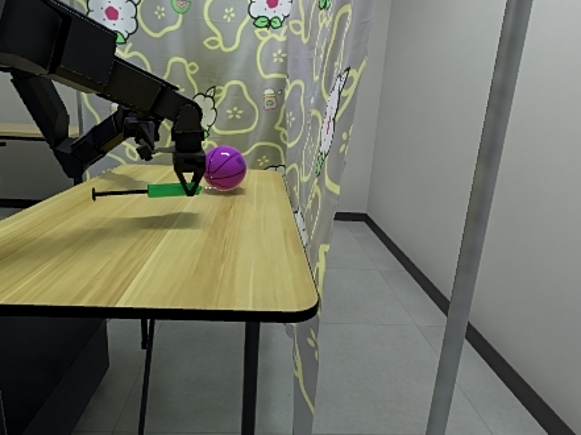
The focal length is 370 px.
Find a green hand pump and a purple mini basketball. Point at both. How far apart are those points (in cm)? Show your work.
Green hand pump: pixel (173, 187), depth ≈ 80.7 cm
Purple mini basketball: pixel (233, 168), depth ≈ 102.7 cm
Difference across the image ≈ 12.3 cm
Depth difference = 102.7 - 80.7 = 22.0 cm
Distance = √(difference across the image² + depth difference²) = √(12.3² + 22.0²) = 25.2 cm
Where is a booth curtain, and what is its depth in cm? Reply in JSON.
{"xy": [335, 11], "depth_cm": 74.4}
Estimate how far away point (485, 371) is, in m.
1.48
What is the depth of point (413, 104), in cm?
239.5
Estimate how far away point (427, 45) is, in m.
2.22
